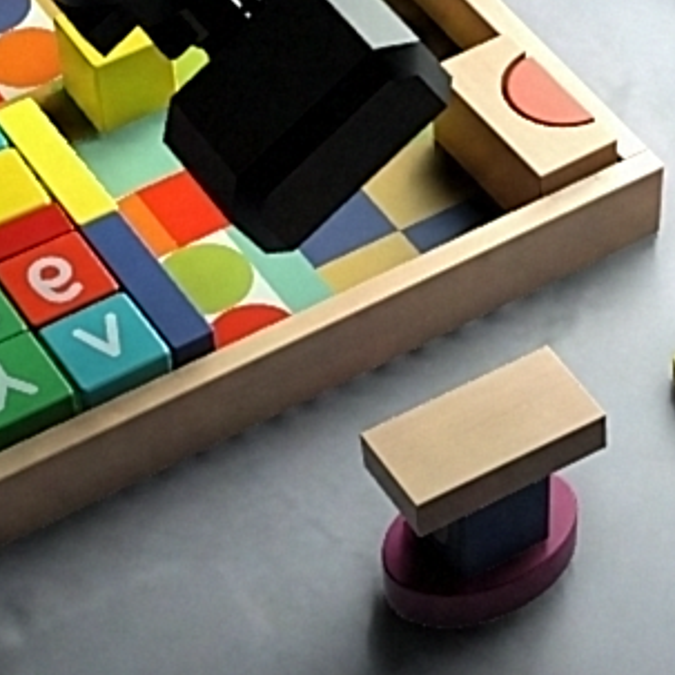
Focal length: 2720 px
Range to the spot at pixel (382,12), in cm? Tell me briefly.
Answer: The camera depth at the spot at pixel (382,12) is 64.2cm.
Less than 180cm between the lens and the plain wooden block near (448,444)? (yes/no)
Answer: yes
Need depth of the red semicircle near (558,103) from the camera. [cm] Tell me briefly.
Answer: The camera depth at the red semicircle near (558,103) is 83.5cm.
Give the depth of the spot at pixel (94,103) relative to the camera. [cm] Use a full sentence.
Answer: The distance between the lens and the spot at pixel (94,103) is 86.9cm.
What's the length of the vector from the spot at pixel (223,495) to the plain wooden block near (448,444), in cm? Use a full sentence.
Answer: The Euclidean distance from the spot at pixel (223,495) to the plain wooden block near (448,444) measures 9.3cm.
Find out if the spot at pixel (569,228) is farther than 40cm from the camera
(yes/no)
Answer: yes
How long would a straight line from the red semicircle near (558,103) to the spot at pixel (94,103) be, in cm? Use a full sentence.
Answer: The direct distance between the red semicircle near (558,103) and the spot at pixel (94,103) works out to 14.9cm.
